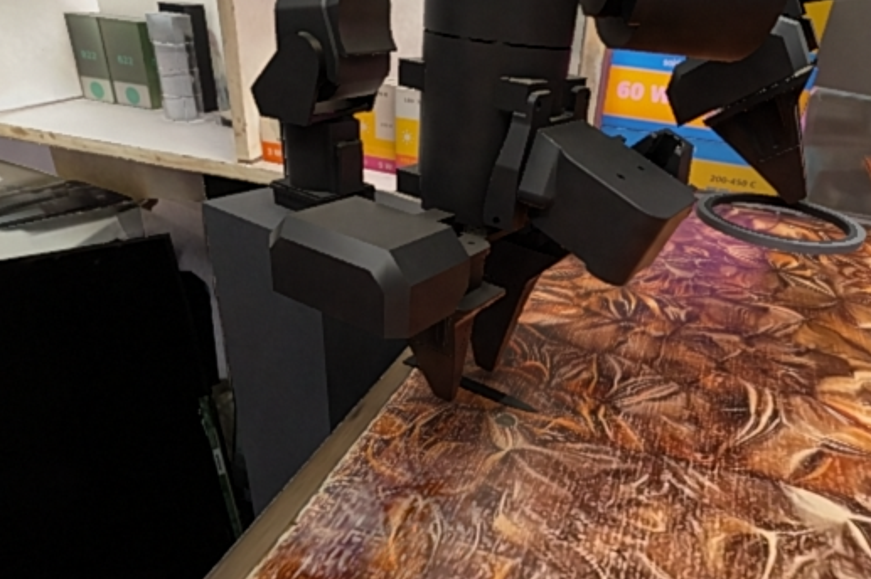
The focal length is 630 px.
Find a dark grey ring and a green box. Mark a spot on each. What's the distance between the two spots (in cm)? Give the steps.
Dark grey ring: pixel (706, 201), depth: about 37.0 cm
Green box: pixel (98, 79), depth: about 101.7 cm
Offset in the image plane: about 85.7 cm
Depth offset = 101.7 - 37.0 = 64.7 cm
Straight-line distance = sqrt(offset in the image plane^2 + depth offset^2) = sqrt(85.7^2 + 64.7^2) = 107.4 cm
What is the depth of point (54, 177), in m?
1.098
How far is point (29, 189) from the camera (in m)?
1.054
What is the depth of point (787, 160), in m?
0.365
